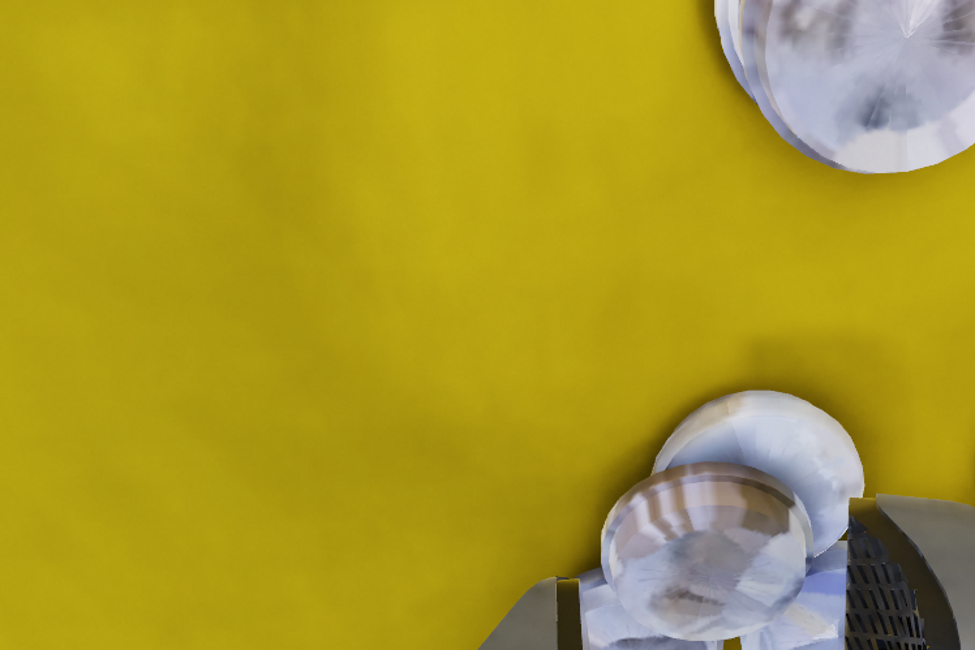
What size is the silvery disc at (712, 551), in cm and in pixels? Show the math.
Physical size ≈ 2.6 cm
Opposite edges: (601, 551), (814, 551)
Apparent size = 814 - 601 = 213 px
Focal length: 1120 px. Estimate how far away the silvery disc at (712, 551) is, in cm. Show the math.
Distance from the camera = focal length · physical size / apparent size = 1120 · 2.6 / 213 = 13.7 cm
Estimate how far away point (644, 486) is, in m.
0.130
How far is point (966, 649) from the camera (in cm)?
8.3
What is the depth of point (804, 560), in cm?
13.2
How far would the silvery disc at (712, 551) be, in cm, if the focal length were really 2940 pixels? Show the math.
Distance from the camera = focal length · physical size / apparent size = 2940 · 2.6 / 213 = 35.9 cm
